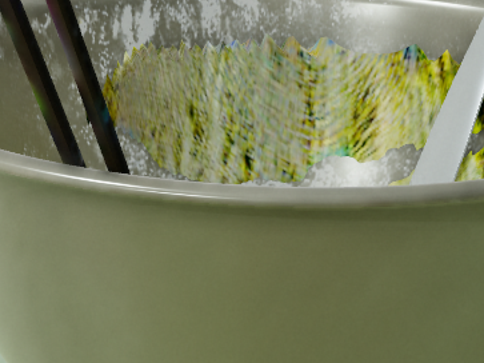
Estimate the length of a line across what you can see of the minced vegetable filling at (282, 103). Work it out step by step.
True span ≈ 5.8 cm
Endpoints: (281, 46), (284, 182)
Span in the image = √((284 - 281)² + (182 - 46)²) = 136 px
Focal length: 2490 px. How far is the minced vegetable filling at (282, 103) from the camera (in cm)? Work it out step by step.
Depth = focal length · true span / span in the image = 2490 · 5.8 / 136 = 106.2 cm
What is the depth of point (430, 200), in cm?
78.5
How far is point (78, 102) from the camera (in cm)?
103.4
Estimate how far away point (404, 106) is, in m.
1.062
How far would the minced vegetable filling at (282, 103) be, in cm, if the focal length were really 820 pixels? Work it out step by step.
Depth = focal length · true span / span in the image = 820 · 5.8 / 136 = 35.0 cm
